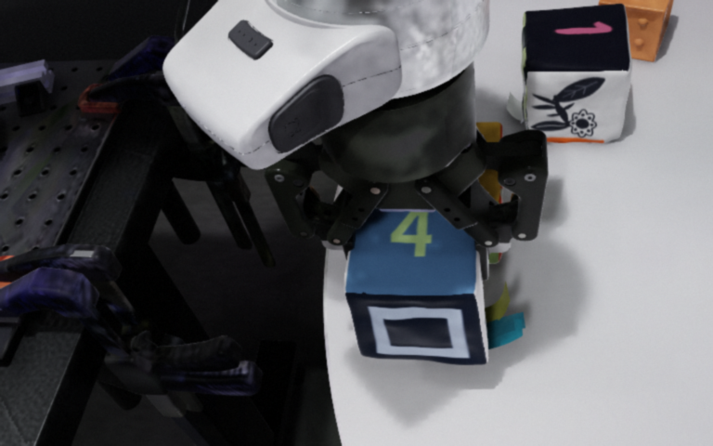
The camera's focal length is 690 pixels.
The image puts the spot at 562,251 at a depth of 50cm.
Measured from the camera, the spot at 329,431 is 121cm away.
Along the camera's viewing axis, the spot at 319,373 is 128cm out.
The distance between the lens and the spot at 321,289 is 139cm.
The spot at 92,416 sits 129cm from the camera.
The nearer to the camera, of the spot at 620,296 and the spot at 108,114, is the spot at 620,296.
